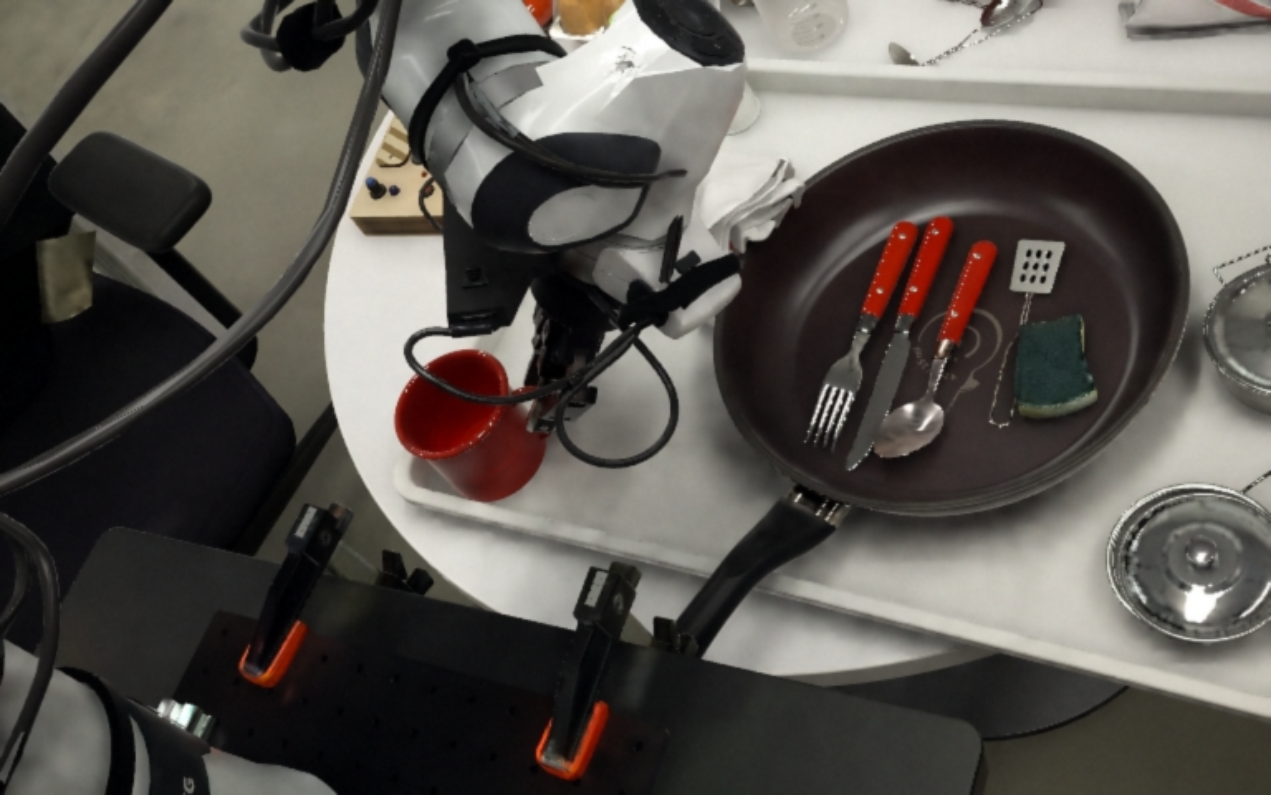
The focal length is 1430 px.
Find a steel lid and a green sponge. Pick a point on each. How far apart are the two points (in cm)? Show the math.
Steel lid: pixel (1195, 573), depth ≈ 79.9 cm
Green sponge: pixel (1040, 376), depth ≈ 92.2 cm
Difference in the image plane ≈ 12.4 cm
Depth difference = 92.2 - 79.9 = 12.3 cm
Straight-line distance = √(difference in the image plane² + depth difference²) = √(12.4² + 12.3²) = 17.5 cm
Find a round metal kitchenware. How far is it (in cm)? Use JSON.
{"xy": [1187, 489], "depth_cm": 84.1}
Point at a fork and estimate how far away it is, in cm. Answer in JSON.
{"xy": [879, 293], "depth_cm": 101.0}
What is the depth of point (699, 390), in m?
1.047
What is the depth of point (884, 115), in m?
1.125
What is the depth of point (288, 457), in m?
1.631
